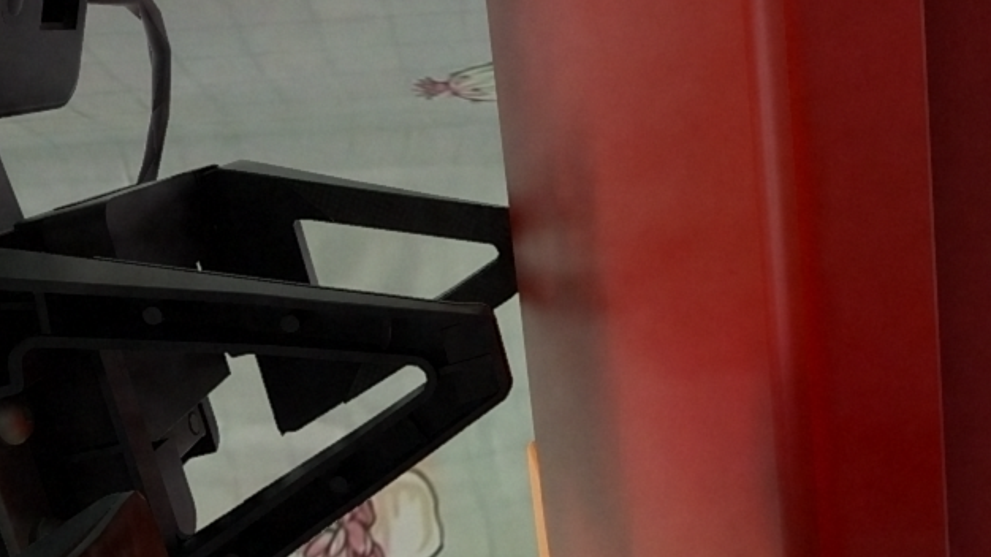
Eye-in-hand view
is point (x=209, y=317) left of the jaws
Yes.
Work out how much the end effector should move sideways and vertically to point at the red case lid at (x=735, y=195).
9 mm to the right / 22 mm up.
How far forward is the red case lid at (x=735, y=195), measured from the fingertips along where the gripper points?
17 mm.
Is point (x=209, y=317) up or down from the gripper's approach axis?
Down.
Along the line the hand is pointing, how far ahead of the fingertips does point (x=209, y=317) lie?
76 mm.
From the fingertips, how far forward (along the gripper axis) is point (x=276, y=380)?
159 mm.
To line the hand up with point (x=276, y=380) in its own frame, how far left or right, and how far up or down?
79 mm to the left / 104 mm down.
